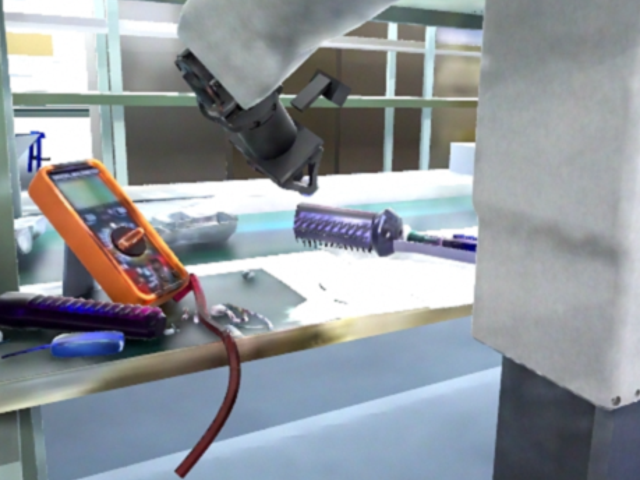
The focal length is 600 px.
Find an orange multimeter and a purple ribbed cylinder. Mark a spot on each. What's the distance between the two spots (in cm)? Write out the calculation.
Orange multimeter: at (95, 240), depth ≈ 62.5 cm
Purple ribbed cylinder: at (89, 320), depth ≈ 57.3 cm
Difference in the image plane ≈ 7.6 cm
Depth difference = 62.5 − 57.3 = 5.2 cm
Straight-line distance = √(difference in the image plane² + depth difference²) = √(7.6² + 5.2²) = 9.2 cm
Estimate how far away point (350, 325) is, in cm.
65.6
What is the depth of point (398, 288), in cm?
73.9
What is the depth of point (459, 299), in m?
0.716
